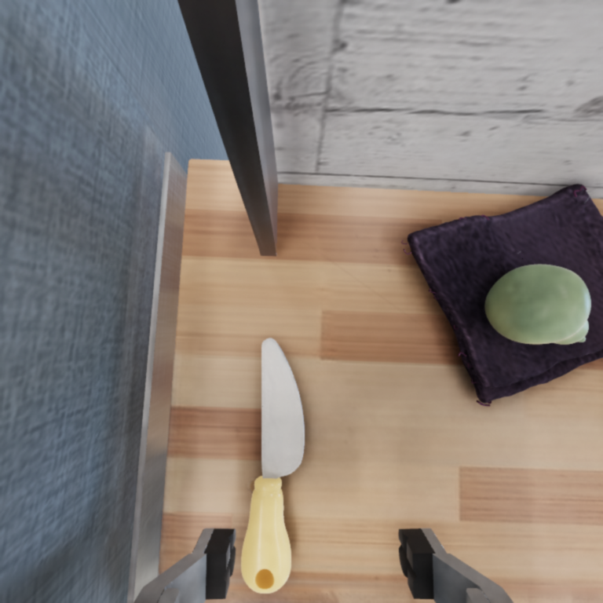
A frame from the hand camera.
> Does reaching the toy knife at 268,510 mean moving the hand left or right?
Left, I think.
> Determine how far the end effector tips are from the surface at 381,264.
Approximately 15.0 centimetres.
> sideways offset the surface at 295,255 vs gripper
Maybe 1.1 centimetres left.
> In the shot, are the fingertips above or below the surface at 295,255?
The fingertips appear below the surface at 295,255 in the shot.
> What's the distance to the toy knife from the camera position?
The camera is 15.0 centimetres from the toy knife.
